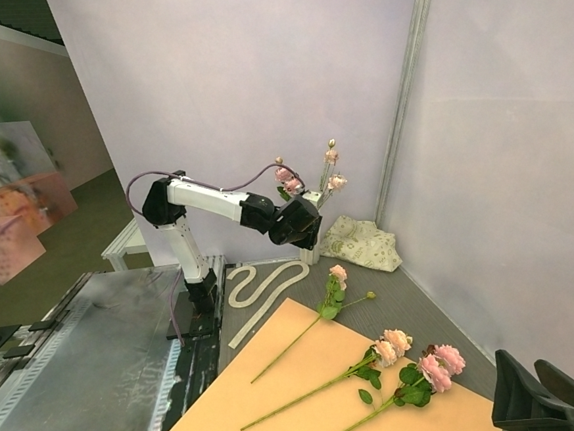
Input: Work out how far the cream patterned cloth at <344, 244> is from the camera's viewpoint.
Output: Close to 94.4 cm.
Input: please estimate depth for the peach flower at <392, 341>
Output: It's roughly 59.5 cm from the lens.
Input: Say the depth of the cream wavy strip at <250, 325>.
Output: 67.7 cm.
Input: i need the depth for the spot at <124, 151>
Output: The camera is 74.4 cm from the spot at <124, 151>.
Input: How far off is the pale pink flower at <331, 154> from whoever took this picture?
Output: The camera is 77.7 cm from the pale pink flower at <331, 154>.
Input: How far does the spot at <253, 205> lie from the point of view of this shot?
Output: 48.7 cm, roughly.
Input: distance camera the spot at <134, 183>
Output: Depth: 79.4 cm.
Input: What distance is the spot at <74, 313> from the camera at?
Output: I'd estimate 71.5 cm.
